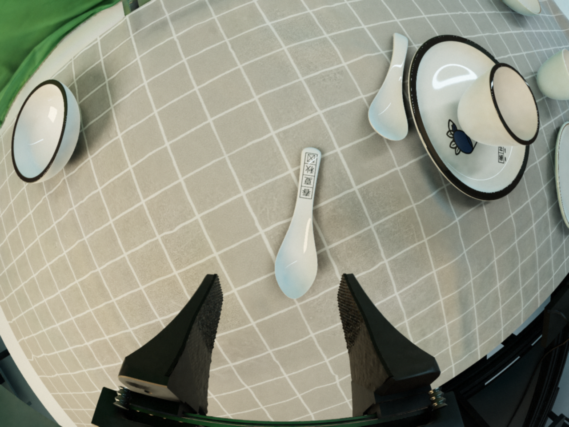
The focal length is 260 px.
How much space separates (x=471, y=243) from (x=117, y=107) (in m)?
0.42

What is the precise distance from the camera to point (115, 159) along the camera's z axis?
222 mm

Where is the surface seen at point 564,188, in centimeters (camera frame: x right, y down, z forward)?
(43.7, -3.9, 22.4)

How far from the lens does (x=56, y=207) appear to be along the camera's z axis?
22.4 centimetres

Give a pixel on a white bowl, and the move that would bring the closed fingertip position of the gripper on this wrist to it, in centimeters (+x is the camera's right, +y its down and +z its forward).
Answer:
(50, 136), offset (-28.2, -13.4, 7.1)

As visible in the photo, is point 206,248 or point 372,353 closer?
point 372,353

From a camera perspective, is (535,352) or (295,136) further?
(535,352)

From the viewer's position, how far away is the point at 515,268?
0.779 ft

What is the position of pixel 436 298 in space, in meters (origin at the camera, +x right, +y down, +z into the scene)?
(0.167, 0.093, 0.237)

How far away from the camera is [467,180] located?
217 millimetres

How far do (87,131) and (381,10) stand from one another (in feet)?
1.19

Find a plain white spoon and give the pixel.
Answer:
(381, 115)

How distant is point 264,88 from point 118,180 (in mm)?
174

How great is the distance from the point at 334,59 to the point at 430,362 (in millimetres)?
253

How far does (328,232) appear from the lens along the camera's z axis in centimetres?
23.0

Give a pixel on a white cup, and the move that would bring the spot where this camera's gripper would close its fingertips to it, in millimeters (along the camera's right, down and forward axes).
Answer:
(508, 110), offset (234, -147, 39)

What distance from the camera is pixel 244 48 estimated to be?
0.706 ft

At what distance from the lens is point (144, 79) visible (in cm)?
21.5

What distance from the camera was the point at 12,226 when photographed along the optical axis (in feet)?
0.74

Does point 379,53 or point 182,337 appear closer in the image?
point 182,337
